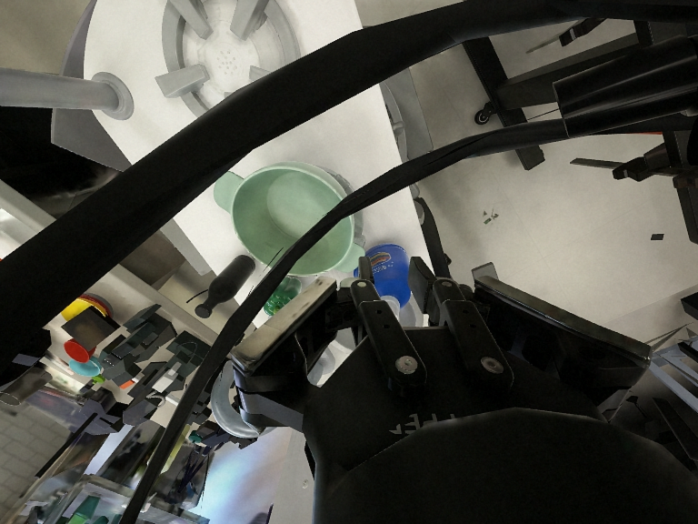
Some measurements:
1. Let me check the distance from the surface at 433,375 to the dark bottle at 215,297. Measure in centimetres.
About 27.5 cm
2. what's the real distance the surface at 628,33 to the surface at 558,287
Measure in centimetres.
About 105.4 cm
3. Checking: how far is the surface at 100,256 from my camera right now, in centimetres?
About 1.9 cm
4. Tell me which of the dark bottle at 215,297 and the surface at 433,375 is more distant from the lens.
The dark bottle at 215,297
